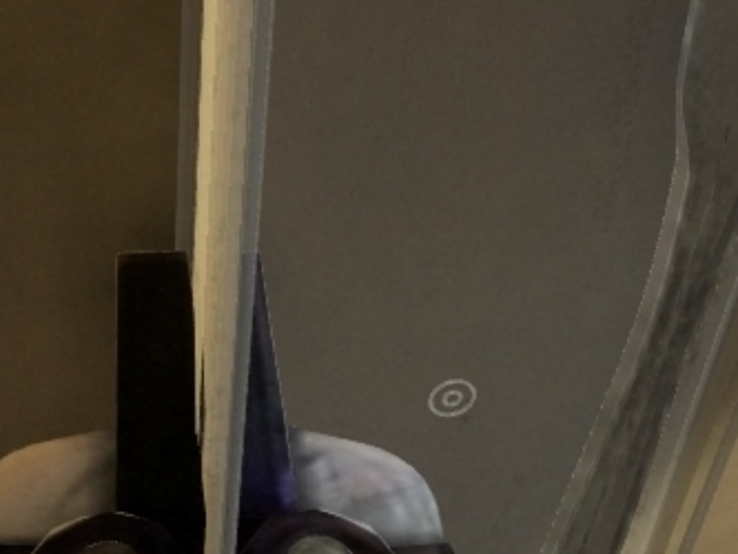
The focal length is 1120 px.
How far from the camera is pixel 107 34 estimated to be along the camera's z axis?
11.4cm

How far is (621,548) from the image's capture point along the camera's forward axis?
161 millimetres

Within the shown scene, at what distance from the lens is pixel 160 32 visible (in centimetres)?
11.6

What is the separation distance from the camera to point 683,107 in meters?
0.12

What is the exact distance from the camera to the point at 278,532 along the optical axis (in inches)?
3.28

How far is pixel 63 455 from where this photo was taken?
9.4 centimetres

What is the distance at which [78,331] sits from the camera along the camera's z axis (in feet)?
0.45
